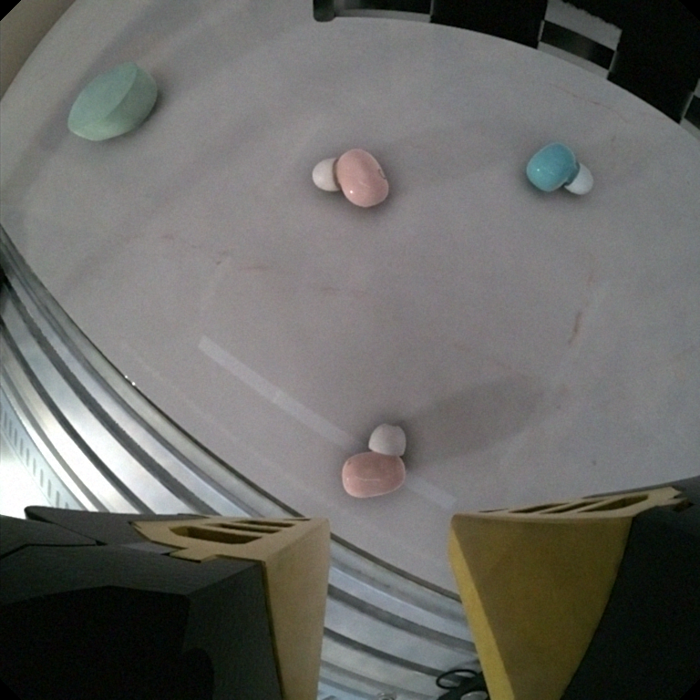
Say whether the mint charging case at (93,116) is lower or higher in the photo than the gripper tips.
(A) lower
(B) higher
(B) higher
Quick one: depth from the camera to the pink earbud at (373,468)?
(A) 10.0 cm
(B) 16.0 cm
(A) 10.0 cm
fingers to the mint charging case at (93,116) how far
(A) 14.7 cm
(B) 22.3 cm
(B) 22.3 cm
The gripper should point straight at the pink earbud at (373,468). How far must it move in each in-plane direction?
0.3 cm to the left and 1.4 cm up
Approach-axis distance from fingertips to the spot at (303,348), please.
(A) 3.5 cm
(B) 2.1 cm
(A) 3.5 cm
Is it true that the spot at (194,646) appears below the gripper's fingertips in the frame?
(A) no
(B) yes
(B) yes
